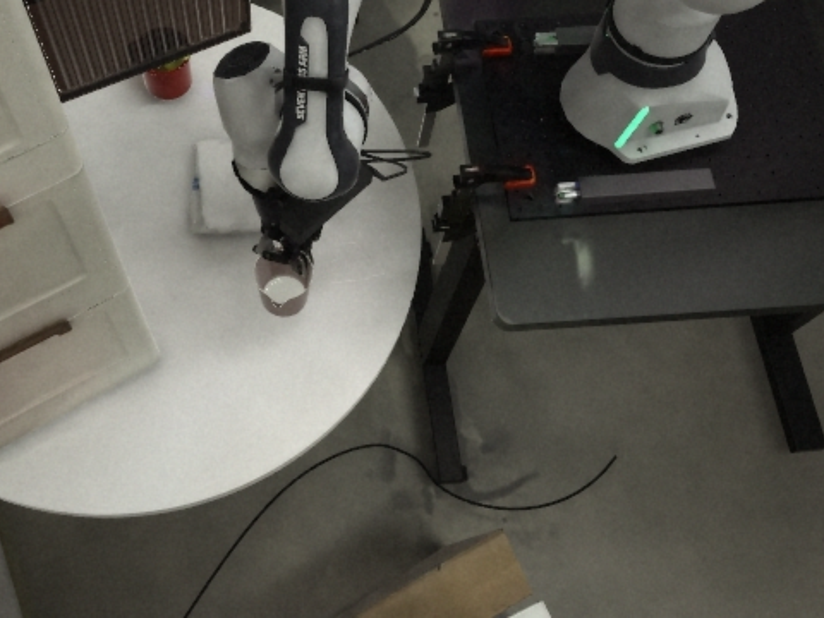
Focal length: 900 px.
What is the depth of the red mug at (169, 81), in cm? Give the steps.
Physical span ~ 7.5 cm
Opposite edges: (147, 89), (192, 75)
Span in the image = sqrt((192 - 147)**2 + (89 - 75)**2) = 47 px
Distance = focal length * physical span / span in the image = 900 * 7.5 / 47 = 143.6 cm
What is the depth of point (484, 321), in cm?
214.6
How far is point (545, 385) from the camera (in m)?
2.09
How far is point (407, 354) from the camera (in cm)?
211.2
